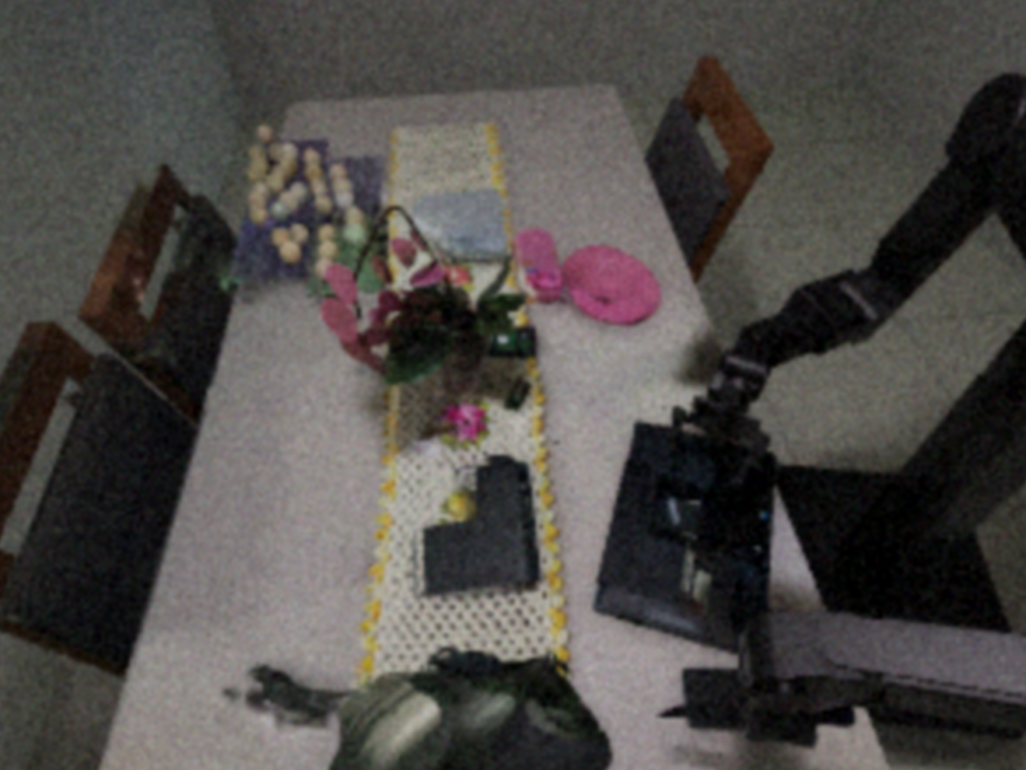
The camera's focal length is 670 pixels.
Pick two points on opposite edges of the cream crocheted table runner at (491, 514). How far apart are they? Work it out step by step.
Physical size ≈ 27.8 cm
Edges: (381, 526), (552, 508)
Size in the image = √((552 - 381)² + (526 - 508)²) = 172 px
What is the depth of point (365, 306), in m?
1.419
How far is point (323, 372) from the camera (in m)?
1.298
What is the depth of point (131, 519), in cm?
112.7
